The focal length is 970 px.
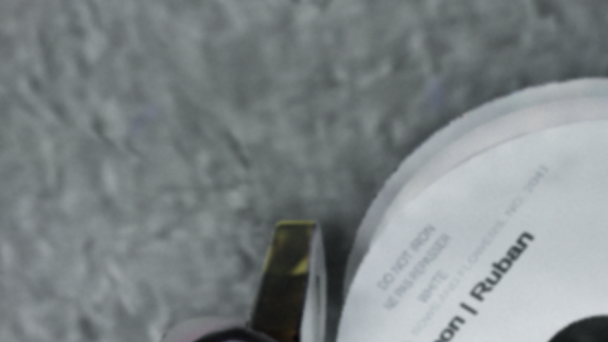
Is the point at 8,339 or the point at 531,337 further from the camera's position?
the point at 8,339

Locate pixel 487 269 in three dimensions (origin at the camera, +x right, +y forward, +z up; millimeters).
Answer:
(27, 141, -14)

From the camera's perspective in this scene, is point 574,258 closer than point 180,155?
Yes

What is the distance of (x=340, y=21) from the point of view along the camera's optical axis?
5.88 inches

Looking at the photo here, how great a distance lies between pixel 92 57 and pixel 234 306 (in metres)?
0.049

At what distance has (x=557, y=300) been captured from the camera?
0.142 metres

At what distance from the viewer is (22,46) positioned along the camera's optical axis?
0.157 m

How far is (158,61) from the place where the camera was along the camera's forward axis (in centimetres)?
15.5

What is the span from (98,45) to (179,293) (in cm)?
4.5

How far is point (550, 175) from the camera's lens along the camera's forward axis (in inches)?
5.31

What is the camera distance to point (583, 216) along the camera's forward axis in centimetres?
13.7

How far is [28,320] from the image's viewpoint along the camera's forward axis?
17.5 centimetres

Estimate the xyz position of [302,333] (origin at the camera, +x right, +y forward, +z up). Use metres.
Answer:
(0.000, 0.124, -0.021)

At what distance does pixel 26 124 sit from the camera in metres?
0.161

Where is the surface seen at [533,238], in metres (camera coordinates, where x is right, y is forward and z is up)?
(0.033, 0.139, -0.010)

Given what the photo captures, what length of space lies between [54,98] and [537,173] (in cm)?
7.8

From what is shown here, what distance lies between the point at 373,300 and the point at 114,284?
5.0 cm

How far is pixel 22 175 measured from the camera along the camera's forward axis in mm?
165

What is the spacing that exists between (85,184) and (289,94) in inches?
1.50

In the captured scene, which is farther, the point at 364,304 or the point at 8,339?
the point at 8,339

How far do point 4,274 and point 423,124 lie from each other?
0.078 metres
